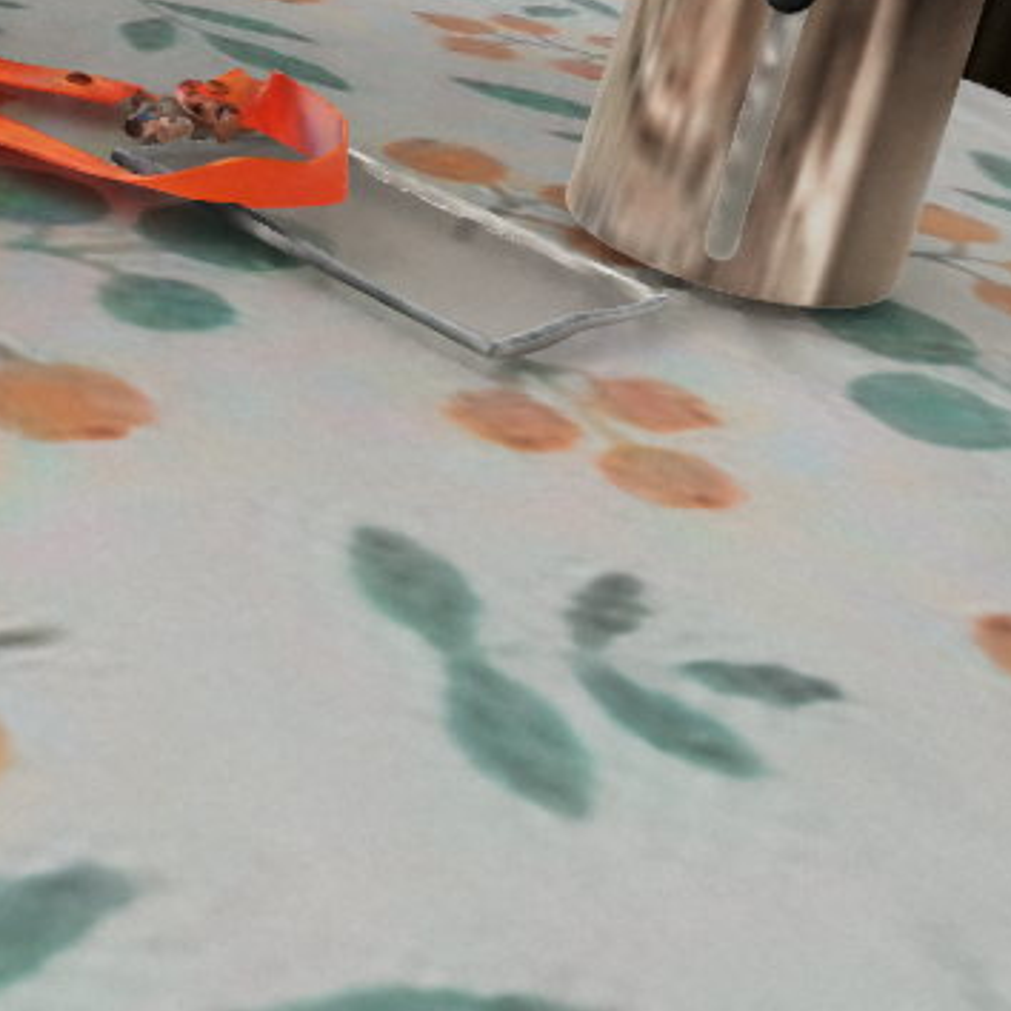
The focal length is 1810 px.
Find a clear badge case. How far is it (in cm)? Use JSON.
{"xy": [526, 275], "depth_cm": 32.6}
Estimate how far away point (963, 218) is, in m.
0.439
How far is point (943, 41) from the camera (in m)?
0.333
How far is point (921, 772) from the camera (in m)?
0.209
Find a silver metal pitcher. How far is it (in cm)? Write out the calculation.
Pixel: (792, 187)
Edges: (626, 4), (953, 102)
Span in the image = √((953 − 626)² + (102 − 4)²) = 341 px
True span ≈ 6.4 cm
Distance = focal length × true span / span in the image = 1810 × 6.4 / 341 = 34.0 cm
